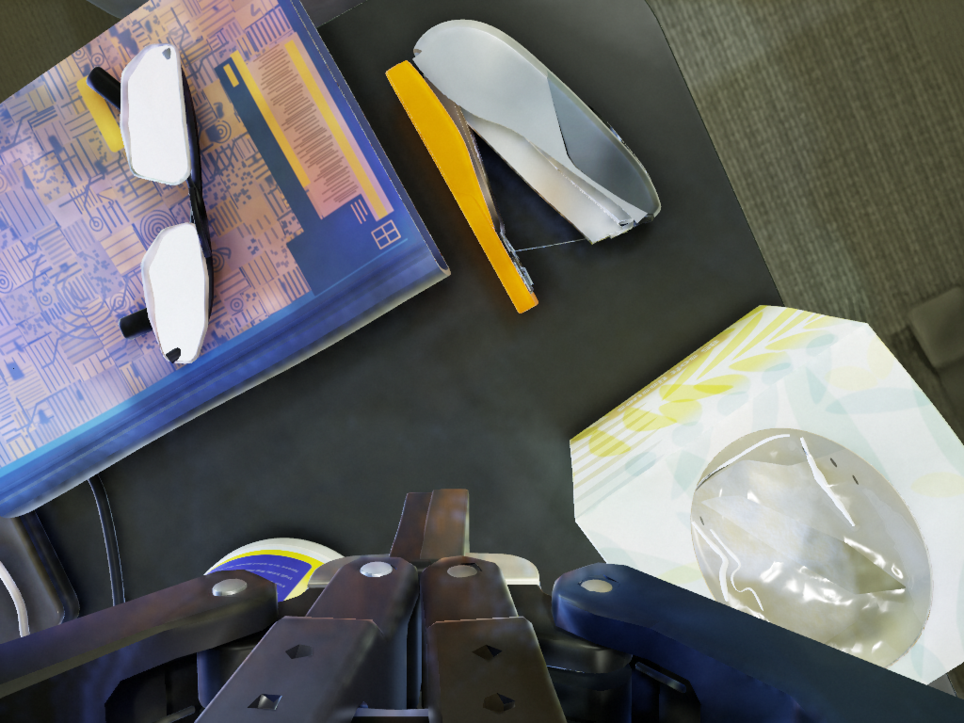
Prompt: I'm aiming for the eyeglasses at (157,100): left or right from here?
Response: Left

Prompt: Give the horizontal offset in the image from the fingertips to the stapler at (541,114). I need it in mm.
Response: Right by 35 mm

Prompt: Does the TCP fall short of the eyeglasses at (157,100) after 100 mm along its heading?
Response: Yes

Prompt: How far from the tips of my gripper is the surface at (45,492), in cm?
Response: 29 cm

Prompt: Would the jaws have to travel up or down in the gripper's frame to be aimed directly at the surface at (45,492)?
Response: Down

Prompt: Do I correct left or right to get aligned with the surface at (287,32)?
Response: Left

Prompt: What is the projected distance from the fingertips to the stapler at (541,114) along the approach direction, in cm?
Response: 21 cm

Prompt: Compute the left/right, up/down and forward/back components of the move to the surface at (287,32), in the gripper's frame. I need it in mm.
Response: Left by 73 mm, up by 148 mm and forward by 197 mm

